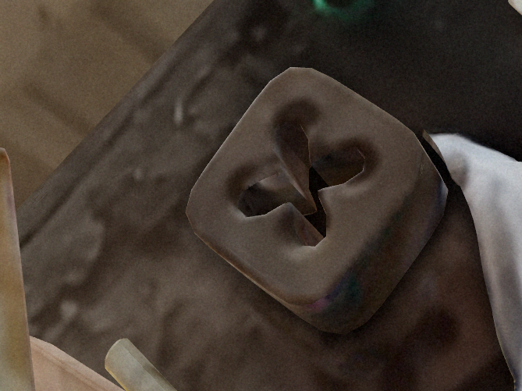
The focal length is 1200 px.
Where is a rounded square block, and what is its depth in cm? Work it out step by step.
Pixel: (272, 157)
Edge pixels: (230, 132), (411, 264)
Size in the image = √((411 − 230)² + (264 − 132)²) = 224 px
Actual size ≈ 5.0 cm
Depth = focal length × actual size / size in the image = 1200 × 5.0 / 224 = 26.8 cm
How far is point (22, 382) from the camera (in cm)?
17.2
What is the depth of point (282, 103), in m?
0.269
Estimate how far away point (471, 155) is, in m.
0.264
